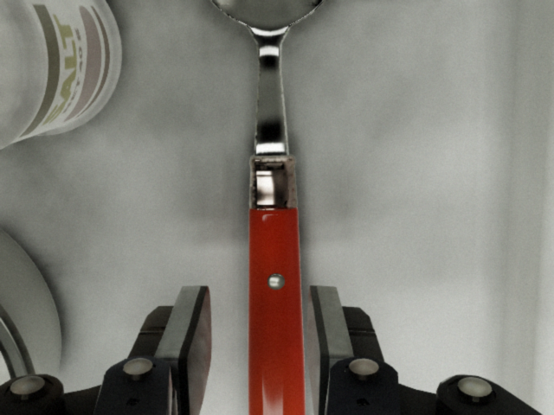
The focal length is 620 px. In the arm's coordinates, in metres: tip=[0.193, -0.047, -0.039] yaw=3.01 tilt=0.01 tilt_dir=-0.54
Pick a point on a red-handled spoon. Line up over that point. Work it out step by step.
Red-handled spoon: pixel (277, 207)
Spot straight below the gripper: (259, 295)
Gap right in the image ≈ 0.005 m
Gap up in the image ≈ 0.025 m
Image right, in the arm's axes = (cos(yaw), sin(yaw)) = (cos(3.01), sin(3.01)) = (-0.991, 0.131)
Image up, in the arm's axes = (-sin(yaw), cos(yaw)) = (-0.131, -0.991)
Move = gap right * image right + gap up * image up = 0.005 * (-0.991, 0.131) + 0.025 * (-0.131, -0.991) = (-0.008, -0.024) m
Goal = tip + move = (0.193, -0.047) + (-0.008, -0.024) = (0.185, -0.071) m
Length of the move = sqrt((-0.008)^2 + (-0.024)^2) = 0.025 m
Lined up already (within 0.02 m)? 0.025 >= 0.02, so no
